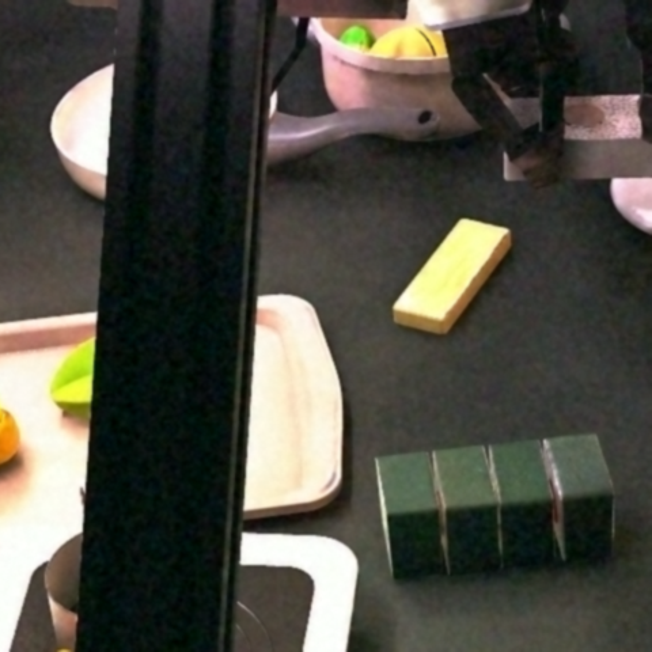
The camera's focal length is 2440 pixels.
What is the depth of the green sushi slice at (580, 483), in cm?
98.8
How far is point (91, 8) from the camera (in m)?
1.389
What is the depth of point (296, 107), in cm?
128.1
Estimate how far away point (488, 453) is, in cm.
104.8
